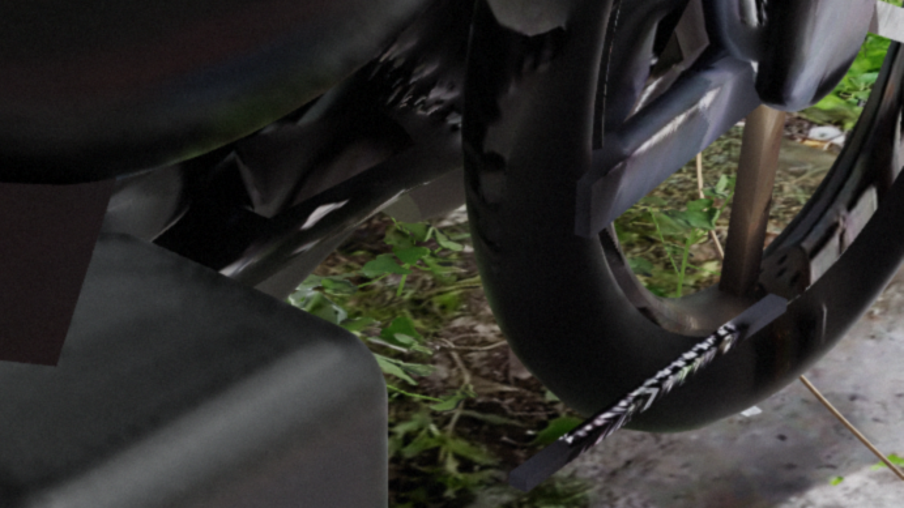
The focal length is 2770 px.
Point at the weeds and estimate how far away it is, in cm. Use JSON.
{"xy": [375, 268], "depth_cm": 216.6}
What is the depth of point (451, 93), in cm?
160.3
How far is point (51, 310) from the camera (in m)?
1.244
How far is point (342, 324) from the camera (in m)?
2.136
